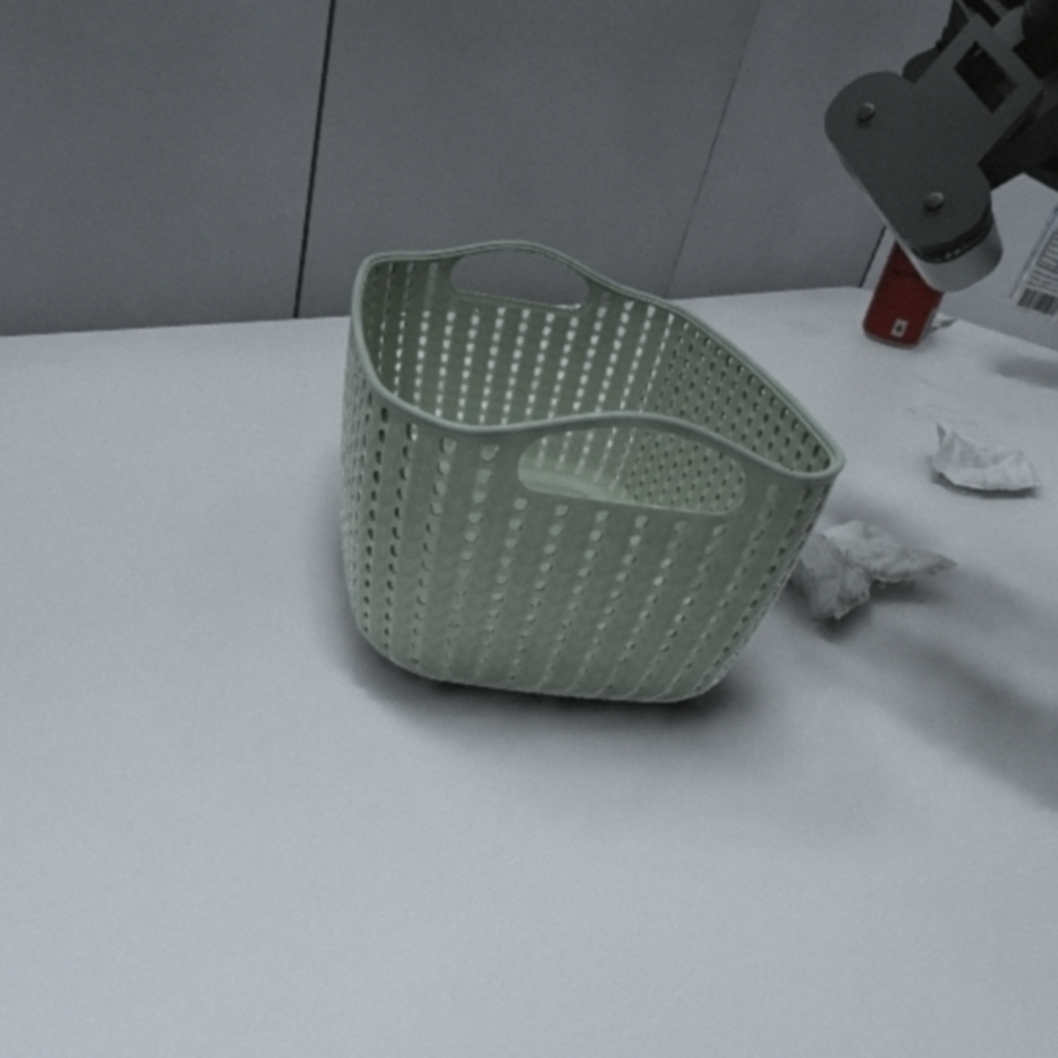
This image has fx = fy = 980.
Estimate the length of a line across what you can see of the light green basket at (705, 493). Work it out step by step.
Actual size: about 14.1 cm
Edge pixels: (340, 448), (828, 496)
Size in pixels = sqrt((828 - 340)^2 + (496 - 448)^2) = 490 px
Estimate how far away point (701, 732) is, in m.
0.32
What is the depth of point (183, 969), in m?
0.21
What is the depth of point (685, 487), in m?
0.40
